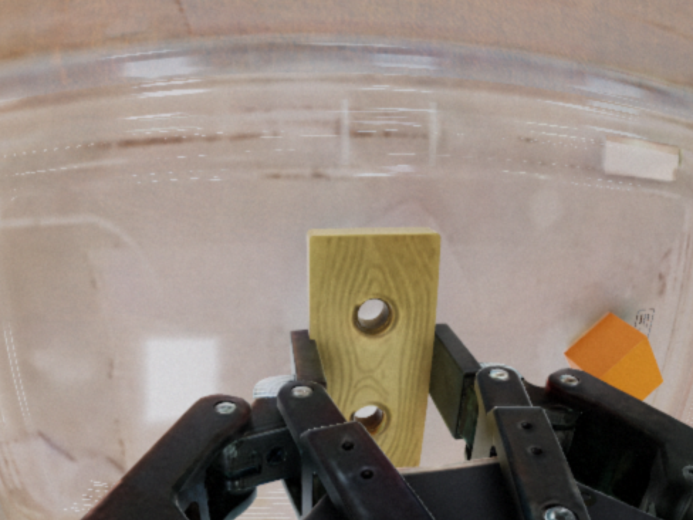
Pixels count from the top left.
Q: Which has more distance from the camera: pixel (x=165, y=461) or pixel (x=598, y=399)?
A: Pixel (x=598, y=399).
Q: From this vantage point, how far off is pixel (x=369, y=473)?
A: 85 millimetres.
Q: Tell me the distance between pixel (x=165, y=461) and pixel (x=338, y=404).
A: 79 millimetres.
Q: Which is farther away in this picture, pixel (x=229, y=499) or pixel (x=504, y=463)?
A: Pixel (x=229, y=499).
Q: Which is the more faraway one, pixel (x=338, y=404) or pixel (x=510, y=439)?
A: Pixel (x=338, y=404).
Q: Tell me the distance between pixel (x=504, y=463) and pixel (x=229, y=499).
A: 64 millimetres.
